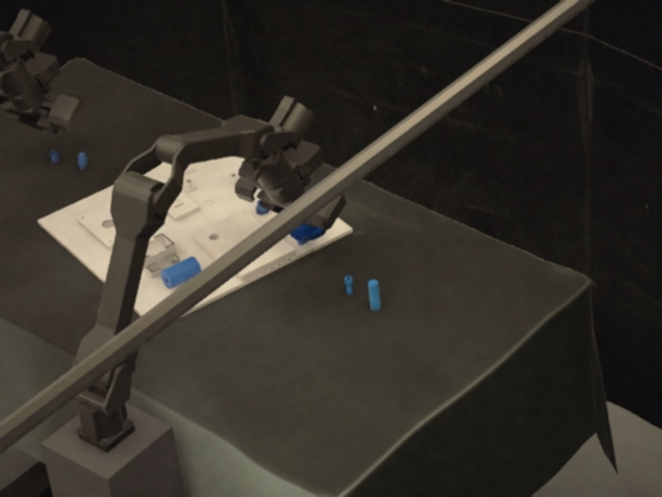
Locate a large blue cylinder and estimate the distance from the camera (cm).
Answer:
(188, 272), 361.6 cm

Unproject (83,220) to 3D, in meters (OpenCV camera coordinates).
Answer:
(-0.417, -0.048, 3.784)

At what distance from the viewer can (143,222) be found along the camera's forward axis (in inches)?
126.99

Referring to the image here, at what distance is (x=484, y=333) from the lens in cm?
346.5

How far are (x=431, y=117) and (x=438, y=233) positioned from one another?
1633 mm

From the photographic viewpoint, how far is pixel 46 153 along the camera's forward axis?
398.3cm

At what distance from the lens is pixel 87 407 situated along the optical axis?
3303 millimetres

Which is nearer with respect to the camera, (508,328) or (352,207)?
(508,328)

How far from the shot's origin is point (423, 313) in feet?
11.552

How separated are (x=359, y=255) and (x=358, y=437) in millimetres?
445

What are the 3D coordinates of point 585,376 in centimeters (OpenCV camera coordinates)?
(41.0, 20.6, 361.9)

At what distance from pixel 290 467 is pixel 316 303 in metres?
0.382

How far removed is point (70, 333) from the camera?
356.5cm

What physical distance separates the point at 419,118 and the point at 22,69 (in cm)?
182.6

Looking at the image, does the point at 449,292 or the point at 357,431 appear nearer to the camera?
the point at 357,431

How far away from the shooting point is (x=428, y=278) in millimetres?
3592

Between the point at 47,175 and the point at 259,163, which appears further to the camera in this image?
the point at 47,175

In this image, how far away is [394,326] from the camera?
11.486 feet
